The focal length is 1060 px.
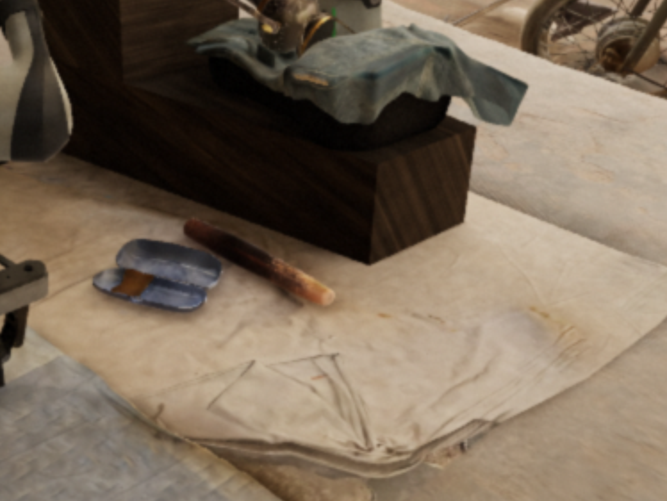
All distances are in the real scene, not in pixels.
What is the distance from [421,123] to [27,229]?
0.59 m

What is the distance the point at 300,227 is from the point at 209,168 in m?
0.18

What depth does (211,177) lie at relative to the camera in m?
1.64

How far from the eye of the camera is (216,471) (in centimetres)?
111.2

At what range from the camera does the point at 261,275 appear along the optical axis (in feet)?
4.81

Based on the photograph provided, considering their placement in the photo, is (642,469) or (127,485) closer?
(127,485)

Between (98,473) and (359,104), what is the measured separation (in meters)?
0.60

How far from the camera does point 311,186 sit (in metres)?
1.54

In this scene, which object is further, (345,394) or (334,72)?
(334,72)

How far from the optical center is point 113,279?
145.3 cm

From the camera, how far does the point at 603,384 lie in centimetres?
130.9

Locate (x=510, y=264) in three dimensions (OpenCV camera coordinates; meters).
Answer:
(0.261, 0.021, 1.559)

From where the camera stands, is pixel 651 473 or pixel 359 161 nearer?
pixel 651 473

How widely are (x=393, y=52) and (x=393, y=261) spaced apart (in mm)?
303

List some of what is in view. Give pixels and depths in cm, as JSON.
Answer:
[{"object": "crumpled cloth", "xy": [402, 56], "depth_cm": 142.6}, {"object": "brown wooden stick", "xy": [218, 239], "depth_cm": 151.1}, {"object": "ornate ewer", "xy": [286, 16], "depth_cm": 154.5}, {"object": "blue open glasses case", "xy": [177, 273], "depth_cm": 146.7}]

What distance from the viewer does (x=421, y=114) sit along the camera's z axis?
60.07 inches

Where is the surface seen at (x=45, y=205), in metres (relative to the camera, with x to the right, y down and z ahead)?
(-0.439, -0.068, 1.637)

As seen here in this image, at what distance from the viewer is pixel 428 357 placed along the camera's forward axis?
1333 mm
